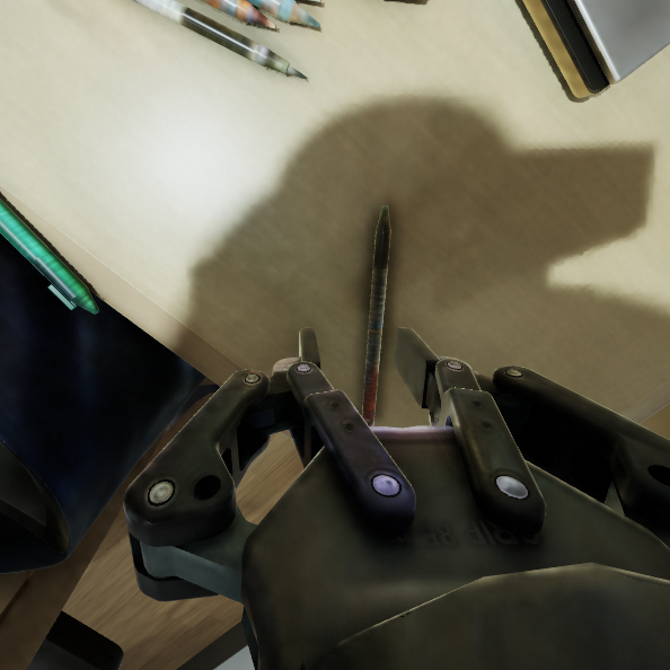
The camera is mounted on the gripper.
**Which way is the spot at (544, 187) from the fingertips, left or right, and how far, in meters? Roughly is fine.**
It comes to 0.10 meters to the right.

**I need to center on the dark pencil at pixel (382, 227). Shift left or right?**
Right, no doubt.

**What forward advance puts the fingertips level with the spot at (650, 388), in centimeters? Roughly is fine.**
The spot at (650, 388) is 2 centimeters ahead.

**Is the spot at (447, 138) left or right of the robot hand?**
Right, no doubt.

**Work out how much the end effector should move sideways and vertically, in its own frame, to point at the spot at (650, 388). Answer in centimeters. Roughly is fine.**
In gripper coordinates, pointing the fingers straight at the spot at (650, 388) calls for a shift of 18 centimeters to the right and 4 centimeters down.

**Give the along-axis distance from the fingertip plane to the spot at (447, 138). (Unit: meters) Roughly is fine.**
It's 0.02 meters.

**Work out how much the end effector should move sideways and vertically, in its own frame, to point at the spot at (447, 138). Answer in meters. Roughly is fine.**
In the tool frame, pointing the fingers straight at the spot at (447, 138) calls for a shift of 0.04 meters to the right and 0.10 meters up.

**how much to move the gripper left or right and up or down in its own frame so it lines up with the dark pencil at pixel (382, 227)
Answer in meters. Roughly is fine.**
Shift 0.01 meters to the right and 0.06 meters up.

